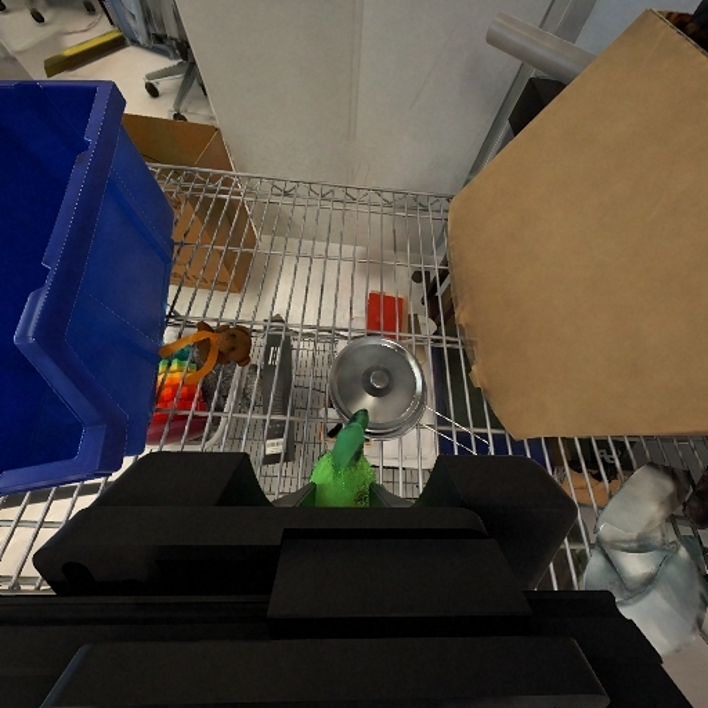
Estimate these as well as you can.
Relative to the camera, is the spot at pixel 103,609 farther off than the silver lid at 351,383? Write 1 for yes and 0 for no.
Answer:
0
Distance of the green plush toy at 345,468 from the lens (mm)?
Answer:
roughly 129 mm
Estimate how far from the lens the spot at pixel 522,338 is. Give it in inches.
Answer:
roughly 10.2 in
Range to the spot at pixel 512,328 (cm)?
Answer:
roughly 26.8 cm
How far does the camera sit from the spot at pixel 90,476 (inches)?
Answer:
roughly 6.5 in
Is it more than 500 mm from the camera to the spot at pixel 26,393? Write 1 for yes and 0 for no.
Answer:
0
